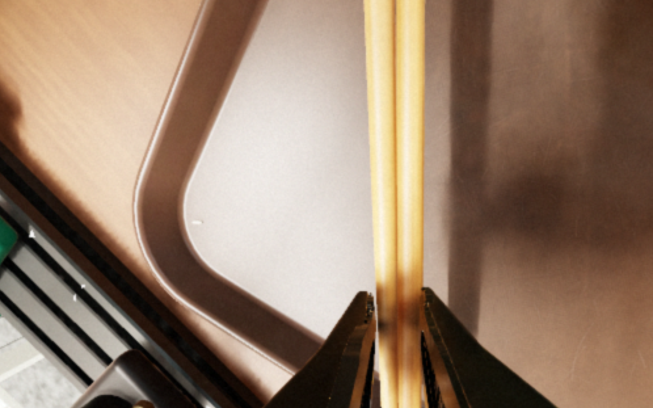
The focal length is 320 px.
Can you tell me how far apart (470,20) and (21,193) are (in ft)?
0.771

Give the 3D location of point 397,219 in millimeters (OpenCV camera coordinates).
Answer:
(21, 4, 88)

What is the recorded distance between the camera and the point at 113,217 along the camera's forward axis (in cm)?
19.5

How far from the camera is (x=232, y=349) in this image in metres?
0.188

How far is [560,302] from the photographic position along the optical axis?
0.124 meters

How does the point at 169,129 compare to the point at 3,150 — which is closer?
the point at 169,129

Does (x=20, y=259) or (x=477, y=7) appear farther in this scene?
(x=20, y=259)

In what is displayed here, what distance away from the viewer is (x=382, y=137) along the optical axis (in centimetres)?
8.2

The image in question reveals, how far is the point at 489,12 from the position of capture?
114 millimetres

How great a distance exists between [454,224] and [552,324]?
0.063 meters

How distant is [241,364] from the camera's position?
0.188 metres

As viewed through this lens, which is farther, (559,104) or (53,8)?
(53,8)

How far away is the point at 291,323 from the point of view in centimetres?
16.7

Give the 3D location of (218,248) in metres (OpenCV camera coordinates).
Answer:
(-0.051, 0.022, 0.173)

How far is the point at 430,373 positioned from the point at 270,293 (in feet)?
0.343

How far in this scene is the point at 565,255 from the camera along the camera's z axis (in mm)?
120

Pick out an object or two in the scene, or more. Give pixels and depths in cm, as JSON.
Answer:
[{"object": "wooden chopstick", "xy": [387, 240], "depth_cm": 8.8}]
